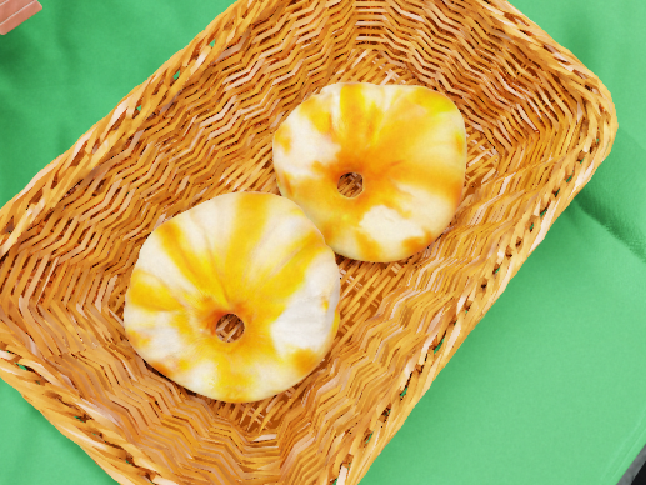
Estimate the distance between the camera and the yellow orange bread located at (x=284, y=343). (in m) 0.384 m
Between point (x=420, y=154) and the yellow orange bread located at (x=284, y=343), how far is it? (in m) 0.120 m
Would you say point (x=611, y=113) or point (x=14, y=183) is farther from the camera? Point (x=14, y=183)
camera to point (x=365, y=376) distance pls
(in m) 0.375 m
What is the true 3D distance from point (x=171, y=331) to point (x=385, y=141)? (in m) 0.145 m
